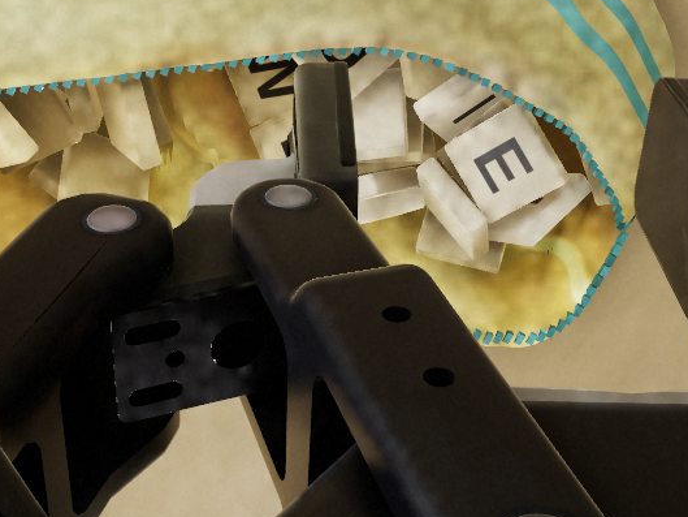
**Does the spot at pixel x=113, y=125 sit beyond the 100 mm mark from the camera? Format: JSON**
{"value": true}

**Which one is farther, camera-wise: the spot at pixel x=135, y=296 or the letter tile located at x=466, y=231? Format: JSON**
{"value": "letter tile located at x=466, y=231"}

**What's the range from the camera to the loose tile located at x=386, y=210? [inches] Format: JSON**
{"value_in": 9.9}

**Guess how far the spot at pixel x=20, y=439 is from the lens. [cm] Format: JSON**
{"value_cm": 10.0}

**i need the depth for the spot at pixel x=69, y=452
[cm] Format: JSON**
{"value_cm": 12.3}

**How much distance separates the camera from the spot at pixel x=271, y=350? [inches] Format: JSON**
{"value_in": 5.0}

